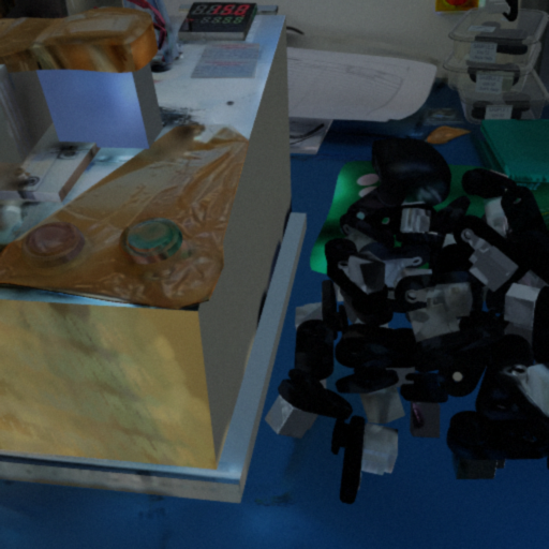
> What's the 3D distance the surface at [231, 41] to the white papers at pixel [387, 93]?
15.4 inches.
> Of the surface at [12, 23] and the white papers at pixel [387, 93], is the latter farther from the camera?
Yes.
> How far from the camera would you say the surface at [231, 41] is?
19.4 inches.
> How much distance lies between the surface at [58, 447] and the surface at [137, 179], point to point?
5.8 inches.
> The surface at [410, 211] is how far from the surface at [110, 67]?
10.3 inches.
> Can you tell me whether the surface at [410, 211] or the surface at [58, 447] is closer to the camera?
The surface at [58, 447].
> what is distance of the surface at [58, 186] to the camera
14.6 inches.
